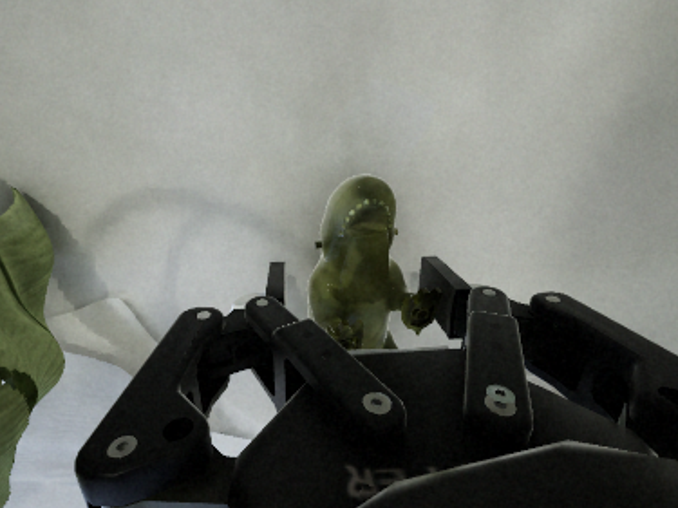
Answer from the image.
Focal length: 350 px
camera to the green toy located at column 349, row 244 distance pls 14 centimeters.
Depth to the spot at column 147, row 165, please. 15 centimeters.
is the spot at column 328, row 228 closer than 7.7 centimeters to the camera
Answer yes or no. No.
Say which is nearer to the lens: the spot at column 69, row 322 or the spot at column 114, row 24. The spot at column 114, row 24.
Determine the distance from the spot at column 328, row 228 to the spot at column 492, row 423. 9 centimeters.
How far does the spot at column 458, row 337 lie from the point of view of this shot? 14 centimeters.
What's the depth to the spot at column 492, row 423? 7 centimeters.
